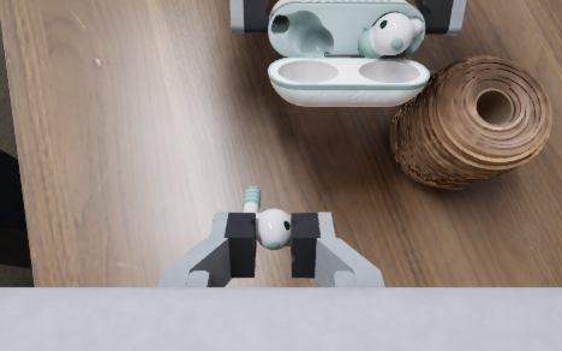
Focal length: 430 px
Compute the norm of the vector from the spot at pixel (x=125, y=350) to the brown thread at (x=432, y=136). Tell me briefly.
Around 18.6 cm, point to point.

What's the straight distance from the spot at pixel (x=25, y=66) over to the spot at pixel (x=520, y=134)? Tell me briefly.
Approximately 32.7 cm.

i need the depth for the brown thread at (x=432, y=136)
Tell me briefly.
I'd estimate 22.8 cm.

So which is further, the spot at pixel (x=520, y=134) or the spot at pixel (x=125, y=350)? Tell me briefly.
My answer is the spot at pixel (x=520, y=134).

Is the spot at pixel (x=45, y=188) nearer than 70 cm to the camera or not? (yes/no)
yes

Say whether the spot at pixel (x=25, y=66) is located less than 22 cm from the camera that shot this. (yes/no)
no

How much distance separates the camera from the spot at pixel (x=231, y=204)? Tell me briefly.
I'd say 28.8 cm.

